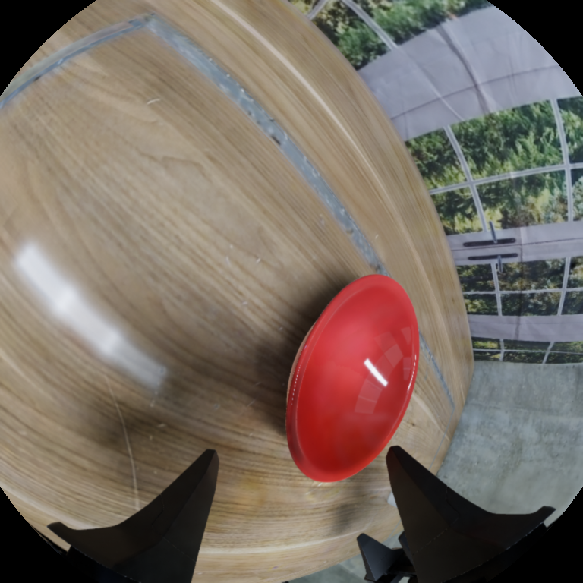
The red bowl at (353, 412) — depth, in inches? A rough figure will do. Just the number.
Answer: 8
Point (77, 277) — depth, in inches? A rough figure will do. Just the number.
Answer: 4
Point (538, 178) — depth, in inches? A rough figure will do. Just the number.
Answer: 9
Point (45, 364) — depth, in inches? A rough figure will do. Just the number.
Answer: 3
